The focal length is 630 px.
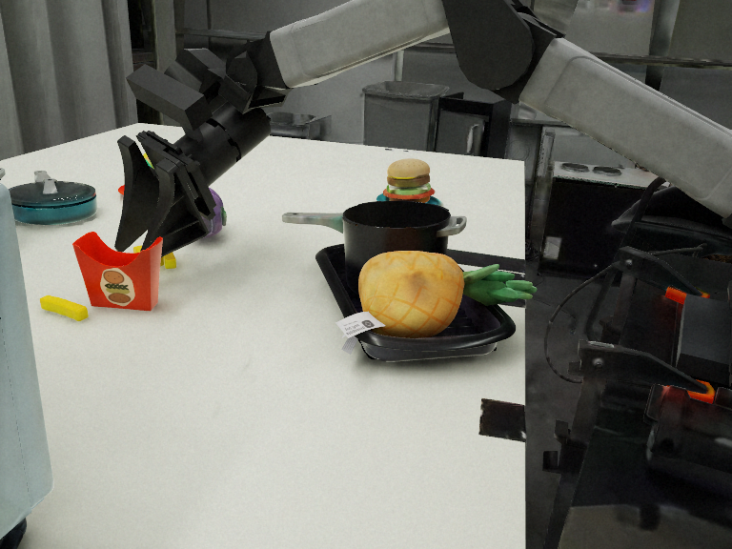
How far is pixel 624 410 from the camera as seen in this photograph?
505 mm

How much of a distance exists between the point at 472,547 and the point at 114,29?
2134mm

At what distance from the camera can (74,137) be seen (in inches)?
68.71

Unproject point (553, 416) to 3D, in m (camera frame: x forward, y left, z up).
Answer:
(1.852, -0.547, -0.413)

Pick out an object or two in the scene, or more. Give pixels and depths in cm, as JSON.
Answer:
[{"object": "toy hamburger", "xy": [421, 167], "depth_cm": 96.6}, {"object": "orange plush pineapple", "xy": [433, 283], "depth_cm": 54.4}, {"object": "red box", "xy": [112, 267], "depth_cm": 59.6}]

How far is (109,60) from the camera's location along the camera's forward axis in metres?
2.060

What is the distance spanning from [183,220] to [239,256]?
111 mm

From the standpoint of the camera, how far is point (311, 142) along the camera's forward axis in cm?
143.5

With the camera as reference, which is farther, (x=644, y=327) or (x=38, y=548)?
(x=644, y=327)

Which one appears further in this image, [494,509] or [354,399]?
[354,399]

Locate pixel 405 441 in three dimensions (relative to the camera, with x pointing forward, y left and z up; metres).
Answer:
(0.456, -0.028, -0.120)

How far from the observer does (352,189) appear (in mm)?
1082

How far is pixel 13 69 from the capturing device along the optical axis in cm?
145.1

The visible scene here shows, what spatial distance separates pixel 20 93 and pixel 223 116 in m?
1.069

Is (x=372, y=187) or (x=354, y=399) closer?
(x=354, y=399)

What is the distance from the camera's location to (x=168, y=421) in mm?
461

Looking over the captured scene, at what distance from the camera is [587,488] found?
1.379 feet

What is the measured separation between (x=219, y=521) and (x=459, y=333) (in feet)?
1.009
